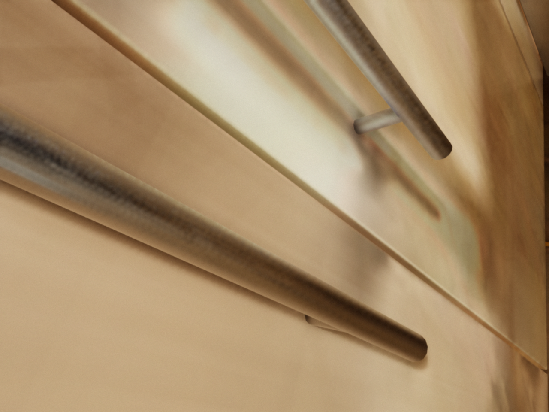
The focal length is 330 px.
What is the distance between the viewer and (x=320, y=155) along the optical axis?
0.162 m

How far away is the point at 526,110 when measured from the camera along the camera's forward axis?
0.461 metres

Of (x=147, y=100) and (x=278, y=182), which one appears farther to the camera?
(x=278, y=182)

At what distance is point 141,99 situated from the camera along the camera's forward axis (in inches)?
4.18

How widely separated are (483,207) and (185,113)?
0.296 meters

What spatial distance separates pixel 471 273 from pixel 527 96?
354 mm

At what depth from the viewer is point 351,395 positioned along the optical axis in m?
0.159

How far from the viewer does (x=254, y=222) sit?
0.131 m

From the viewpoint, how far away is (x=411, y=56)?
24.0 cm

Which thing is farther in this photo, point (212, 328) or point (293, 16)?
point (293, 16)

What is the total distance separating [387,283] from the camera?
18.9 cm

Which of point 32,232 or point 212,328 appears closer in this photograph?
point 32,232

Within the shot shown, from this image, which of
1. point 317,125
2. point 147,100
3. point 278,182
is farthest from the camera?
point 317,125

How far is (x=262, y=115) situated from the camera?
0.140 m

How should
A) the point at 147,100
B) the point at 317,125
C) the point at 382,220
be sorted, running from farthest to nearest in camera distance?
the point at 382,220, the point at 317,125, the point at 147,100

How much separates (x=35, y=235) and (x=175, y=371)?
57 millimetres

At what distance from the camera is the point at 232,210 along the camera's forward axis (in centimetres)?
12.5

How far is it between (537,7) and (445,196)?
0.448m

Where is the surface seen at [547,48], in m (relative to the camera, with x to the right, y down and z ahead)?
(0.439, -0.252, 0.537)

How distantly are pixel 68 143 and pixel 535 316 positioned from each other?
48.6 centimetres

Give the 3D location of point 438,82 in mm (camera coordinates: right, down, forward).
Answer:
(132, -99, 268)

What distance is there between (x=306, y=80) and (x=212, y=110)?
5.8cm

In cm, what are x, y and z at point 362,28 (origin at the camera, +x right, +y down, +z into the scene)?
(3.5, -6.9, 13.1)
